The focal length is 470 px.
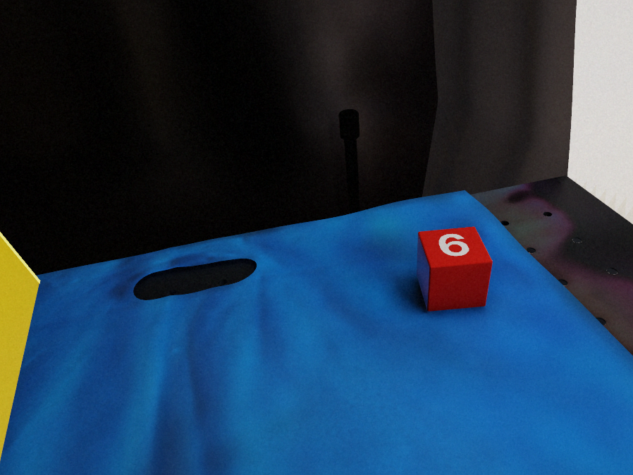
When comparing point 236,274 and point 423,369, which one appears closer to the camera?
point 423,369

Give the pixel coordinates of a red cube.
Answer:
(449, 268)

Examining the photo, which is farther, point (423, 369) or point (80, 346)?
point (80, 346)

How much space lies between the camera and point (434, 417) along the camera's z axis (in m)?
0.190

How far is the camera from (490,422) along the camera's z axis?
0.608 ft

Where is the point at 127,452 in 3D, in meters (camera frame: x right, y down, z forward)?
(-0.078, 0.088, 0.192)

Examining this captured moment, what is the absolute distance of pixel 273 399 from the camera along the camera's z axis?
205 millimetres

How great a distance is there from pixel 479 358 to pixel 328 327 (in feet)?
0.242

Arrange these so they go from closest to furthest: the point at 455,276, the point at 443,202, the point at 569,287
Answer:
the point at 455,276 < the point at 569,287 < the point at 443,202

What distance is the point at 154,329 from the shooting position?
24.8 cm

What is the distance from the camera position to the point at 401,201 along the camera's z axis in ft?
1.066

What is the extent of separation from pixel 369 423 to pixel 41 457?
5.34 inches

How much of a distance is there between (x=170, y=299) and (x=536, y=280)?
200 millimetres

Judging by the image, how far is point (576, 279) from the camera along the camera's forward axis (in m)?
0.250

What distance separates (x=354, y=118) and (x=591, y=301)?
0.603 metres

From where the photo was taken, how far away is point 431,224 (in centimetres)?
30.0

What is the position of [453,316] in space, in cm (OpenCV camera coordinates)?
(6.9, 4.0, 23.4)

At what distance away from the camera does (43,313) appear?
26.8 centimetres
